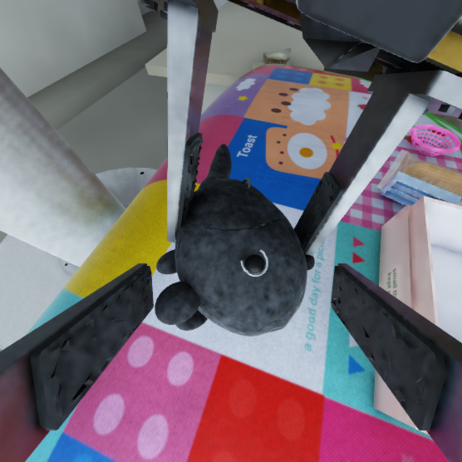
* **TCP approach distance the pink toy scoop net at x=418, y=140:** 244 mm
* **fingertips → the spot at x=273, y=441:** 154 mm
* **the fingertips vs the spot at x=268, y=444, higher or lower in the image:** Higher
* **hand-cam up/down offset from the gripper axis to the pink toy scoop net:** Up: 123 mm
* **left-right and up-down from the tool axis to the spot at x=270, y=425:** Right: 21 mm, then down: 142 mm
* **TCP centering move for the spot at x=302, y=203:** Right: 81 mm, then up: 25 mm
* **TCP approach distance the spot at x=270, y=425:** 39 mm
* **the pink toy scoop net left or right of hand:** Right
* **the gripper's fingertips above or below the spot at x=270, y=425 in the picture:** Above
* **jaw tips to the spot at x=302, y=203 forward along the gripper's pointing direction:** 191 mm
